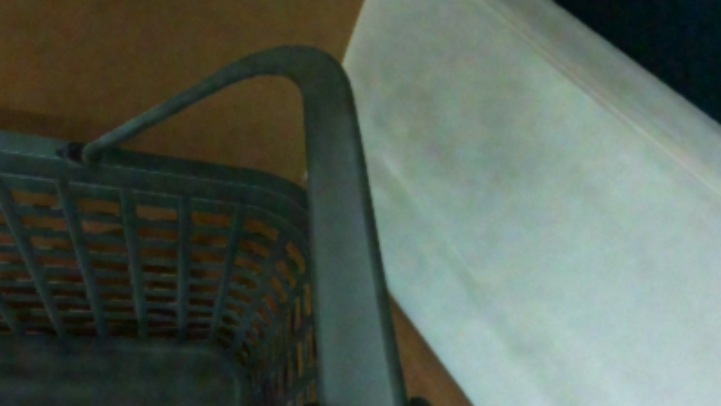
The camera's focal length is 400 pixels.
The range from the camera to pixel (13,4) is 0.289 metres.
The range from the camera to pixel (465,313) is 0.488 metres.
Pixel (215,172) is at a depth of 0.268 metres.
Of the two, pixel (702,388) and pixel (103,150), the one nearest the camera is pixel (103,150).
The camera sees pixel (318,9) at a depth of 0.460 metres.
